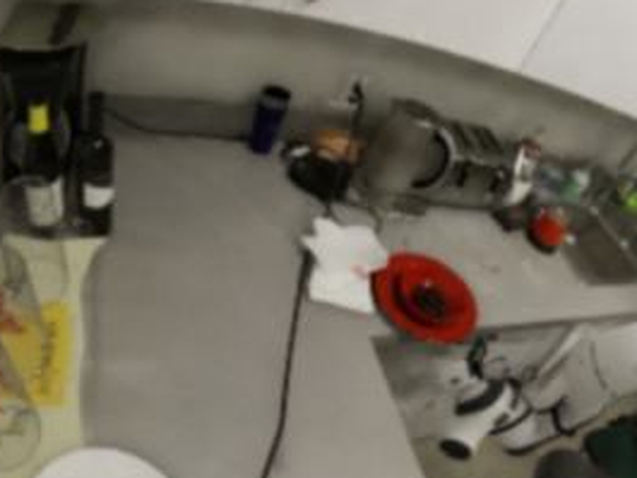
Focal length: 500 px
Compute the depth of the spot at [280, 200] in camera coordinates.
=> I'd estimate 1.21 m.
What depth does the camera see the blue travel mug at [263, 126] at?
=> Approximately 1.25 m.
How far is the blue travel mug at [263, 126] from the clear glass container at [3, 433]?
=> My estimate is 0.91 m.
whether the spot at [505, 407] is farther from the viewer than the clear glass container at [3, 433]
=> Yes.
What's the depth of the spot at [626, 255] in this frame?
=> 1.59 m.
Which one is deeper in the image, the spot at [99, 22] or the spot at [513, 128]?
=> I think the spot at [513, 128].
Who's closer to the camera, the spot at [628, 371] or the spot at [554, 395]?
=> Closer: the spot at [628, 371]
